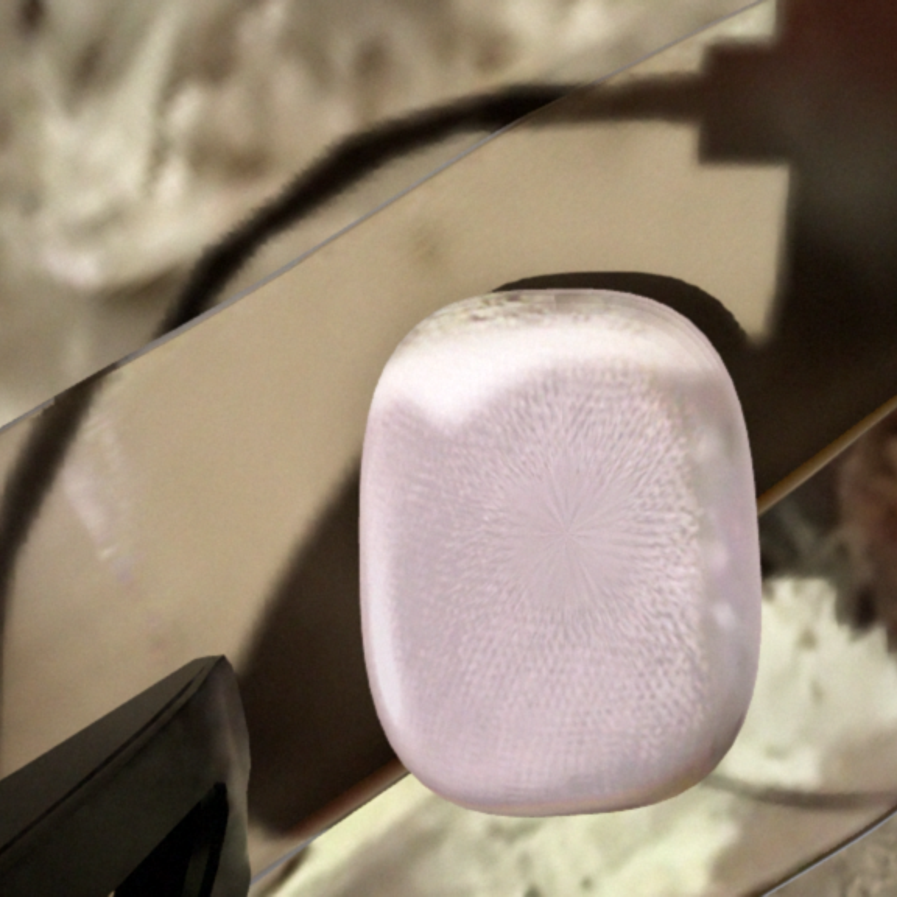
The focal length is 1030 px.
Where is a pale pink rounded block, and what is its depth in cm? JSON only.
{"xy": [601, 615], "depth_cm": 11.5}
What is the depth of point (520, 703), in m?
0.114
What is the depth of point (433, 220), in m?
0.149
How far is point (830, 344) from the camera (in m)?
0.154
